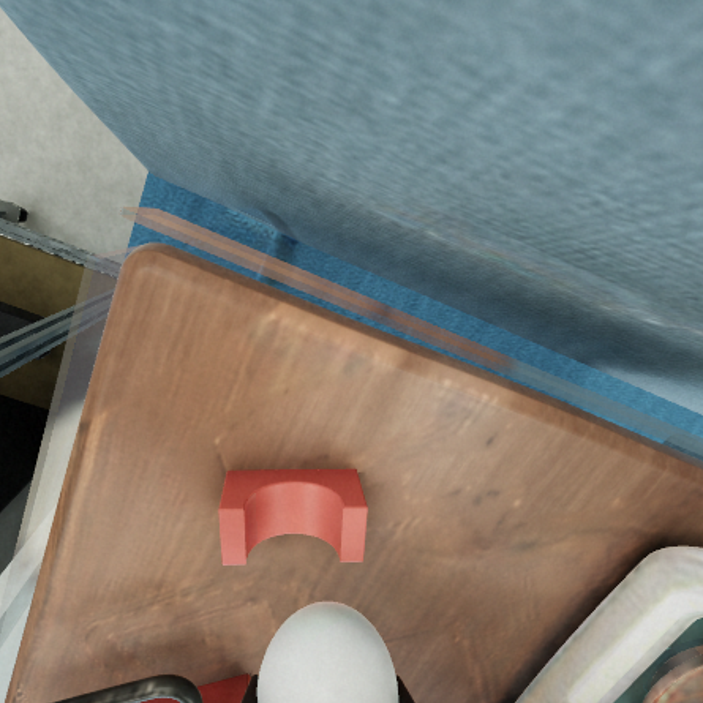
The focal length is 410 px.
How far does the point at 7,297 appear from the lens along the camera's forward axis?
0.576 m

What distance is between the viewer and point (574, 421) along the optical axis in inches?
8.13

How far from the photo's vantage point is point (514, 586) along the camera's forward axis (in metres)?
0.233

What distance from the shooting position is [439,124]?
12.0cm

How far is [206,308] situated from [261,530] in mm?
101

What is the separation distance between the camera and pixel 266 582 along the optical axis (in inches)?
8.11

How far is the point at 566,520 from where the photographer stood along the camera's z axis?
0.731 feet

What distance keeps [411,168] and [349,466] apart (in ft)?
0.420

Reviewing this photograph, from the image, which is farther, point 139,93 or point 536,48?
point 139,93

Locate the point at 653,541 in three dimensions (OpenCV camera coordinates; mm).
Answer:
(154, 100, 237)

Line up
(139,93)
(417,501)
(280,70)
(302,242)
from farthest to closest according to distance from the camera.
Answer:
(302,242), (417,501), (139,93), (280,70)

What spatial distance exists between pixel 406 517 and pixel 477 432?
0.055 meters

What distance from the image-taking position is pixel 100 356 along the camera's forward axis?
0.158 m

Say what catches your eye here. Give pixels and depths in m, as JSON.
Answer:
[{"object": "red arch block", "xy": [310, 492], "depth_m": 0.179}, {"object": "white rounded toy", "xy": [346, 687], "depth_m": 0.105}]

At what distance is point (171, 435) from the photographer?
172 millimetres

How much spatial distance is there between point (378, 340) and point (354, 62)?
10.1 cm

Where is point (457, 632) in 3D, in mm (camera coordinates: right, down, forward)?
(56, 160, 238)

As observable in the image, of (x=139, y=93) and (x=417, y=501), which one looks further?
(x=417, y=501)
